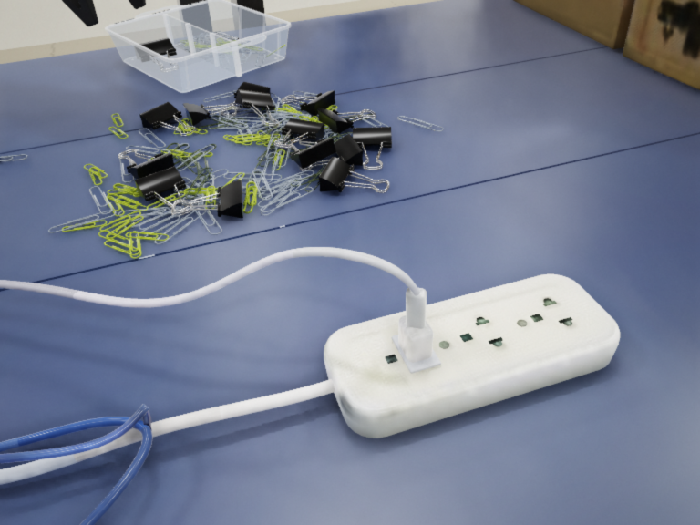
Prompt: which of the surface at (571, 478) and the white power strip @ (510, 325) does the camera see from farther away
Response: the white power strip @ (510, 325)

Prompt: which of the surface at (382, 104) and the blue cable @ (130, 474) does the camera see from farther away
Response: the surface at (382, 104)

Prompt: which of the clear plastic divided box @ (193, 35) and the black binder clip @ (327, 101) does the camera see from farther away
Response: the clear plastic divided box

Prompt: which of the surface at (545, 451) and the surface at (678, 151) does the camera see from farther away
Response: the surface at (678, 151)

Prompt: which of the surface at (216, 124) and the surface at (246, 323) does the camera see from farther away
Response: the surface at (216, 124)

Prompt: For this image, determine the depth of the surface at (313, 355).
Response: 0.326 metres

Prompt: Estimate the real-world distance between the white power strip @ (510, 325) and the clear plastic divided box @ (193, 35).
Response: 0.526 metres

